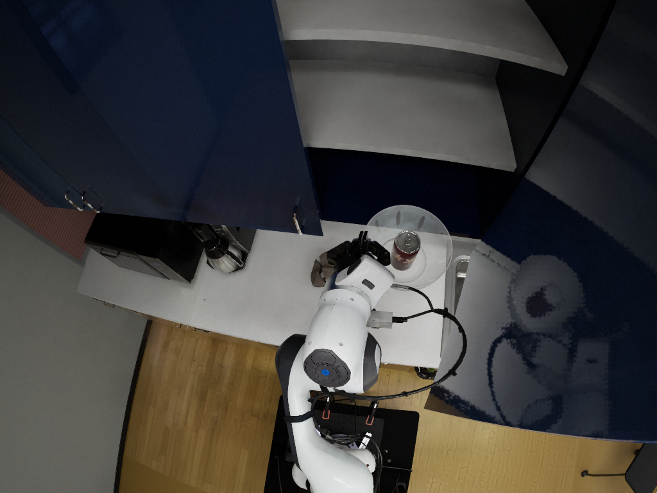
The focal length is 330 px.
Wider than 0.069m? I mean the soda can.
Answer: No
